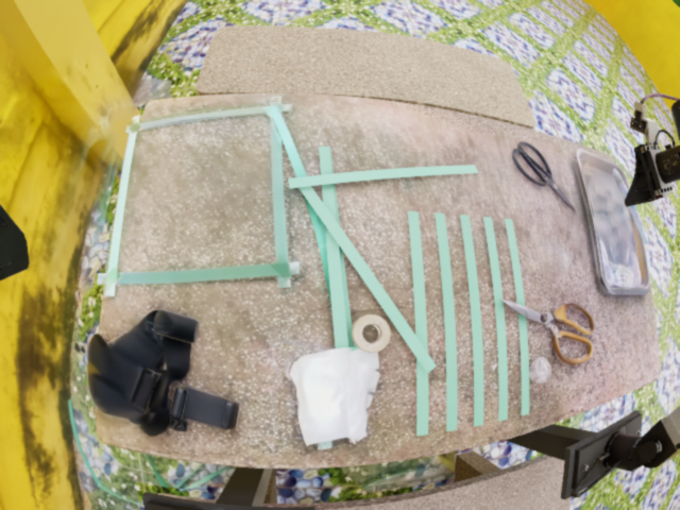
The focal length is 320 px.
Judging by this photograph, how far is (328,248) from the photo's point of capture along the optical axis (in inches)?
15.16

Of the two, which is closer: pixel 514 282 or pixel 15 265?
pixel 15 265

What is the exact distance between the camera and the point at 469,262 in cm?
40.5

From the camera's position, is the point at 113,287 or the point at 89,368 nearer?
the point at 89,368

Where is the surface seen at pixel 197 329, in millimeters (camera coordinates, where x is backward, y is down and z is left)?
(-327, 85, 163)

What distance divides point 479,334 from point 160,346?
0.392 meters

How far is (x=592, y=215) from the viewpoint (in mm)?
441

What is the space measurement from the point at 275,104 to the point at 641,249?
772 millimetres

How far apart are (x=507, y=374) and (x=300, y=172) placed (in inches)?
15.56

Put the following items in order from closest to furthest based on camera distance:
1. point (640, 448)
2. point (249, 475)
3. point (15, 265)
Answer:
1. point (15, 265)
2. point (640, 448)
3. point (249, 475)

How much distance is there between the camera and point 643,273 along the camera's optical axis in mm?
442

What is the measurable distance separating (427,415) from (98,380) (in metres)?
0.399

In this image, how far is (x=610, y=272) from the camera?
1.387 ft

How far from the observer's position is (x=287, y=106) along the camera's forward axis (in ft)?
1.470

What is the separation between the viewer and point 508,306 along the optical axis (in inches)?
15.31

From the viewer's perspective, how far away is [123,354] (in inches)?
11.51

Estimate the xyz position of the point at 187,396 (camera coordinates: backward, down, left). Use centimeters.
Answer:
(-29.1, 15.4, 16.5)

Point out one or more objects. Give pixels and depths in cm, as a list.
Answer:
- green strip (381,173): 42.4 cm
- black strap (116,381): 26.7 cm
